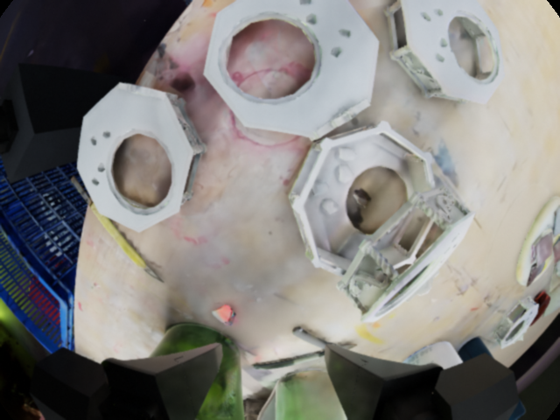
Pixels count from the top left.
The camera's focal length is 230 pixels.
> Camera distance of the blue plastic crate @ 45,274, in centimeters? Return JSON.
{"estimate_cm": 28.1}
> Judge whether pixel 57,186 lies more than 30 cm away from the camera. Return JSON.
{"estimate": true}
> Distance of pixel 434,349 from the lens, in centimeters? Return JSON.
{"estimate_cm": 27.2}
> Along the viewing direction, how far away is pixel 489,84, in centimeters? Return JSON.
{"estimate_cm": 12.5}
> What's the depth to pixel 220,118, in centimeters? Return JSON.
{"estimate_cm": 18.0}
